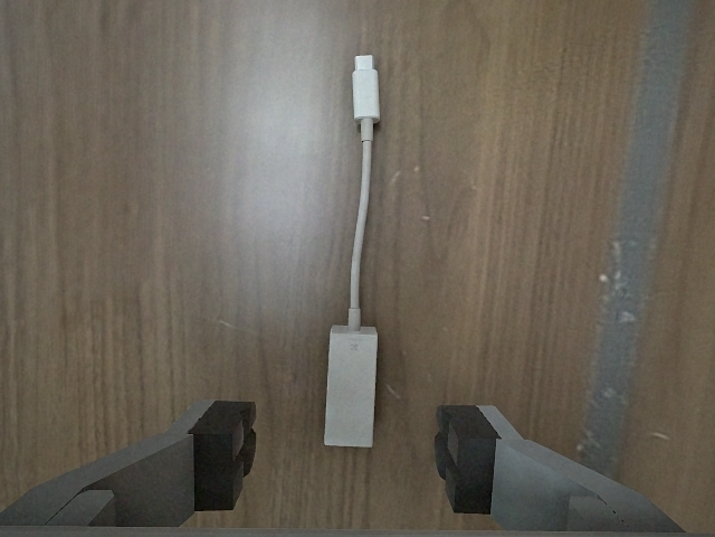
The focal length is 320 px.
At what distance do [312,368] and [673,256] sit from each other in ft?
0.578

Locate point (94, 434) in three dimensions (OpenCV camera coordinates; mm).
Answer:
(-125, 79, 153)

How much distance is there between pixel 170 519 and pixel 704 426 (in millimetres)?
230

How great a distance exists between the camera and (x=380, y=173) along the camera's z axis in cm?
14.4

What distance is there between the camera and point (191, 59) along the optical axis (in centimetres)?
13.8

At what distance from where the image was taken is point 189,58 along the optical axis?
0.138 metres

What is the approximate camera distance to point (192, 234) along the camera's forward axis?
145 mm

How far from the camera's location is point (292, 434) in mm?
155

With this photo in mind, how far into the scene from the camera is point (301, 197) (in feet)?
0.473

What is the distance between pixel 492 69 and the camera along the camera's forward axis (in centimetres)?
14.1

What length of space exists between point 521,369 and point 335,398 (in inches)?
3.51

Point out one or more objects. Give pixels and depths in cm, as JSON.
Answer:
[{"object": "white connector", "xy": [359, 408], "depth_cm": 13.8}]

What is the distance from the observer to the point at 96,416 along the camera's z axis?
152 mm

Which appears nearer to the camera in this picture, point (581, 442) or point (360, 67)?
point (360, 67)

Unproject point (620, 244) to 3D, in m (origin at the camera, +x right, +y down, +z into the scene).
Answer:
(0.122, -0.011, 0.149)

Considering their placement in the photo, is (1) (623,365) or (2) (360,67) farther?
(1) (623,365)

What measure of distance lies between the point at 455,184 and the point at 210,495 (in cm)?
13.8
